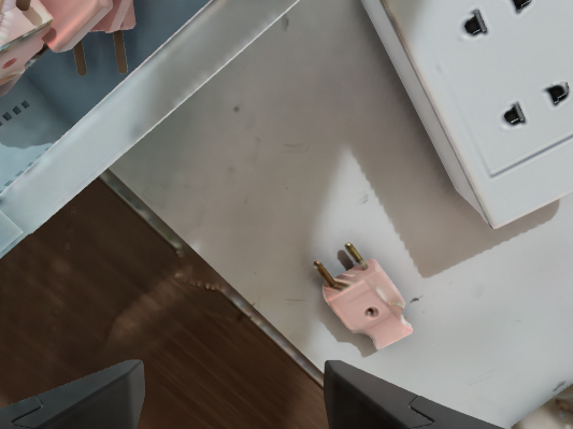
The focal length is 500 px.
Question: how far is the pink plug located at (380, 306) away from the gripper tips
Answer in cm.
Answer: about 14.3 cm

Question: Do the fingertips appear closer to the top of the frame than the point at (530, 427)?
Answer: yes

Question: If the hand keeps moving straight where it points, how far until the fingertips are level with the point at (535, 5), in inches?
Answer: about 2.9 in

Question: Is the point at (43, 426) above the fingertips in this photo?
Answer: no

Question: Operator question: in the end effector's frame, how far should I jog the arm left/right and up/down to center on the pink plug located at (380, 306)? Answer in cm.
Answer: right: 7.0 cm, then down: 3.8 cm

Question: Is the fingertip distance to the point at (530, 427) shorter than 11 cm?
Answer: no

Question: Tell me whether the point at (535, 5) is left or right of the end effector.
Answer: right

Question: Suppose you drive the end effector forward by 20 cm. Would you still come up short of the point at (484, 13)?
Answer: no

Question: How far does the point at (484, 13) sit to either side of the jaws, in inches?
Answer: right: 3.4 in

